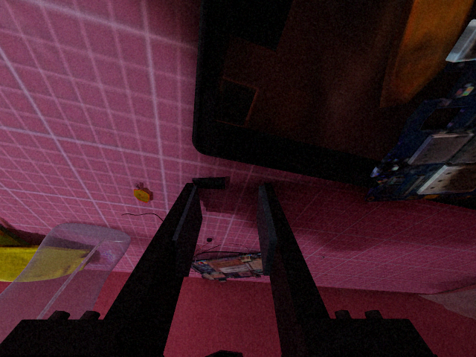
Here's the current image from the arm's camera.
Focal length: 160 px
How far to the side of the end effector does the translucent plastic bag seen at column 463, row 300 lie? Answer in a sentence.
I need to move sideways to line up with the translucent plastic bag, and the move is 31.1 centimeters right.
Does aligning the hand with the blue circuit board seen at column 246, row 268 involve moving right? Yes or no?
Yes
closer to the fingers: the spot at pixel column 430, row 269 or the spot at pixel column 29, row 230
Answer in a sentence.
When the spot at pixel column 430, row 269 and the spot at pixel column 29, row 230 are compared by distance to the fingertips, the closer is the spot at pixel column 29, row 230.
Checking alignment with the spot at pixel column 42, row 232: does the arm go left or right? Answer in a sentence.
From the hand's current position, the spot at pixel column 42, row 232 is to the left.
Tell me the distance from the camera to the translucent plastic bag. Answer in a sentence.
In camera coordinates, the translucent plastic bag has a depth of 21.8 centimeters.
